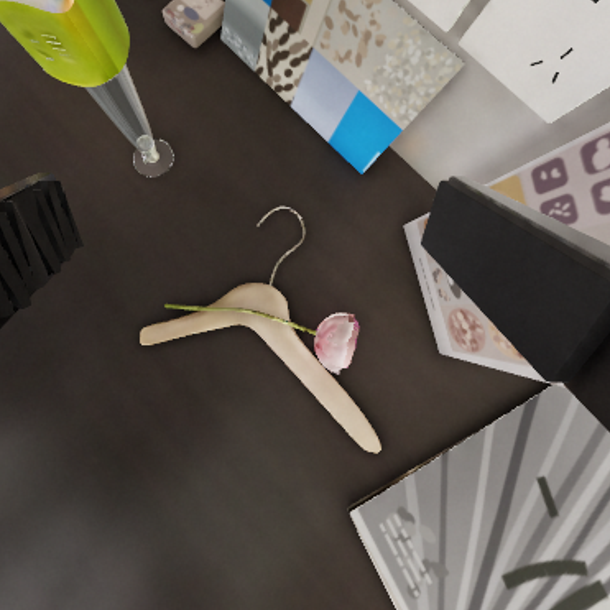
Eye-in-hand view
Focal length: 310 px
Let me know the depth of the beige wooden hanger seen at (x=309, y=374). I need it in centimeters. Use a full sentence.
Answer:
The z-distance from the camera to the beige wooden hanger seen at (x=309, y=374) is 33.4 centimetres.
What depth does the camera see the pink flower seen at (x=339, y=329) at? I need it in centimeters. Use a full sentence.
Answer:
The picture puts the pink flower seen at (x=339, y=329) at a depth of 29.7 centimetres.
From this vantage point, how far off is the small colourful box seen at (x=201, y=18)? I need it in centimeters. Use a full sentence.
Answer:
The small colourful box seen at (x=201, y=18) sits 29.4 centimetres from the camera.
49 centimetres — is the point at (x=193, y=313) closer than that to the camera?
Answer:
Yes
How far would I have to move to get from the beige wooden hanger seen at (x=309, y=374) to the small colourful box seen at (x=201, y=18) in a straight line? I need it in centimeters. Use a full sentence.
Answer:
The distance from the beige wooden hanger seen at (x=309, y=374) to the small colourful box seen at (x=201, y=18) is 41.5 centimetres.
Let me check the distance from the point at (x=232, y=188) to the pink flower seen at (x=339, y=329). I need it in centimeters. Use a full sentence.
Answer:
The pink flower seen at (x=339, y=329) lies at a distance from the point at (x=232, y=188) of about 19.1 centimetres.
